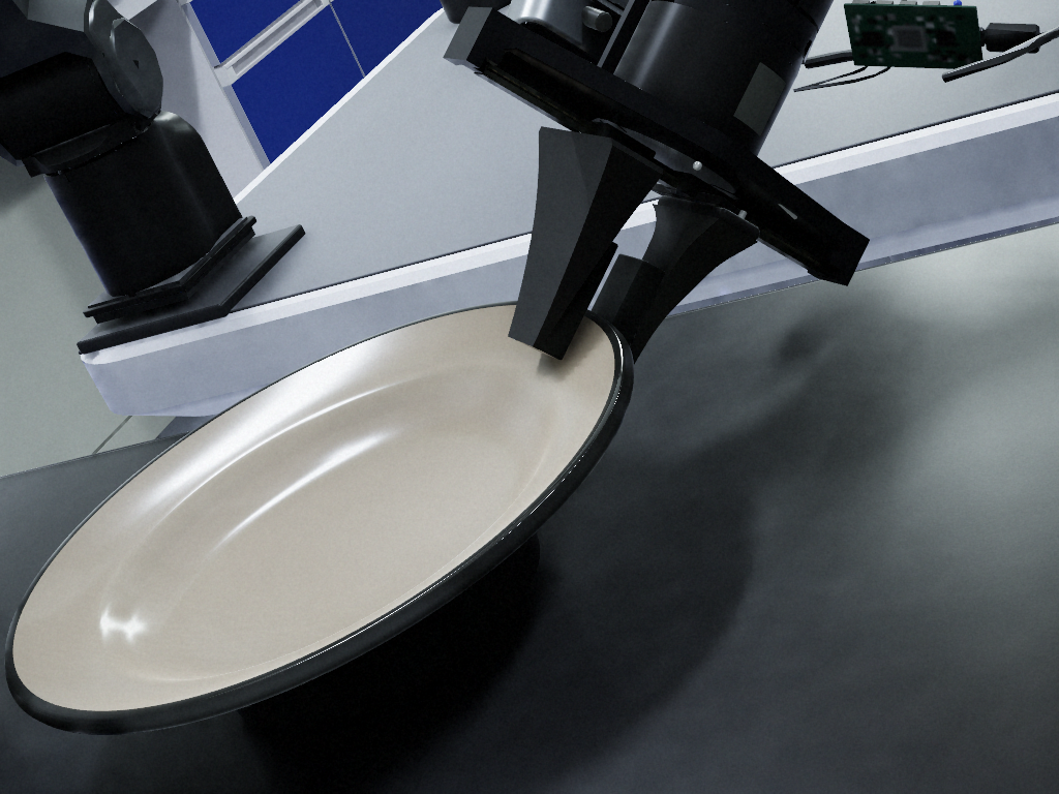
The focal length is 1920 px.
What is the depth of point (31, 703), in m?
0.588
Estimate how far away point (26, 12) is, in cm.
105.0
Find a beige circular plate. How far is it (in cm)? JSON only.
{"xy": [231, 543], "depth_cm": 69.0}
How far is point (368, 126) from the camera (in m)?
1.352
